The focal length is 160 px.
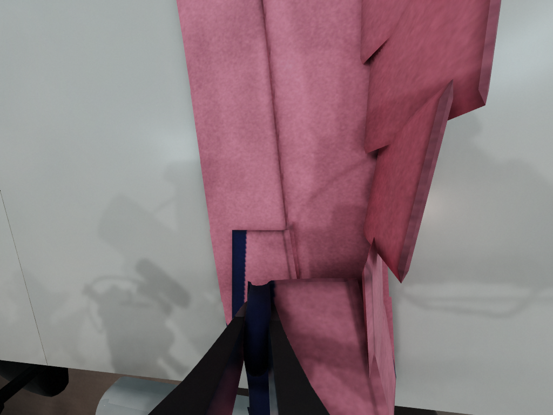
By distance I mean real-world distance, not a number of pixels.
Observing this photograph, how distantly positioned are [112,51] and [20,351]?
20.31 inches

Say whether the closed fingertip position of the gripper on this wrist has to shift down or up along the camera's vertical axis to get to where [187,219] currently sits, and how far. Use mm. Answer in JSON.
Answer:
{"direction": "up", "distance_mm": 45}

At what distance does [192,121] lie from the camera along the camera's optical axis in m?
0.17

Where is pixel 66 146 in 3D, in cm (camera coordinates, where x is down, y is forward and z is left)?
(-8.1, 21.8, 27.8)

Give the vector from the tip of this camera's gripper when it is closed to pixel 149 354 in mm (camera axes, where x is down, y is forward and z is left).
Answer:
(139, 130, 162)

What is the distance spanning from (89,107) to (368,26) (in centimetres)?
30.9

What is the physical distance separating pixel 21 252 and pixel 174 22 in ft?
1.34

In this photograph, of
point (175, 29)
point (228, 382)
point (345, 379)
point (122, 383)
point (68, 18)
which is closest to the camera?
point (228, 382)

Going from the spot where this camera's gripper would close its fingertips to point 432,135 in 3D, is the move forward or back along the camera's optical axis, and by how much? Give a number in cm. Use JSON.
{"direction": "back", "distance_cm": 2.8}

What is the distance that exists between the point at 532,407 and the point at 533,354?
4.7 cm

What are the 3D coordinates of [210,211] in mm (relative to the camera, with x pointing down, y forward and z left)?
(4, 171, 69)

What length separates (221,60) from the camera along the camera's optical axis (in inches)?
5.98

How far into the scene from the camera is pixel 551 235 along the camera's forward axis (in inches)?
4.77

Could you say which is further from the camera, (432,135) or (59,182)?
(59,182)

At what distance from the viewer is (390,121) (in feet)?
0.35

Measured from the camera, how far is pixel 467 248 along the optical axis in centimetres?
13.3

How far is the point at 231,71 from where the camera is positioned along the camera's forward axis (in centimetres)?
15.1

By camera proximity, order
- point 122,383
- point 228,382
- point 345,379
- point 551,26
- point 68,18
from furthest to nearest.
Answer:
point 122,383
point 68,18
point 551,26
point 345,379
point 228,382

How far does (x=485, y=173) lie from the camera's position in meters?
0.13

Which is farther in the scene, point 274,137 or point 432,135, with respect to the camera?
point 274,137

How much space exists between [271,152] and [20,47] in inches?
14.88

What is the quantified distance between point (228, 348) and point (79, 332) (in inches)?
14.30

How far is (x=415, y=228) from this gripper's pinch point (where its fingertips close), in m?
0.09

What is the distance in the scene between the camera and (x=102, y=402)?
262mm

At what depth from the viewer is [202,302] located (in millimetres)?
195

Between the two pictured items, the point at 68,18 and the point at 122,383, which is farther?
the point at 122,383

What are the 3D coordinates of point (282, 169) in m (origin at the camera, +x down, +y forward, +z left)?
(-0.036, 0.154, -0.005)
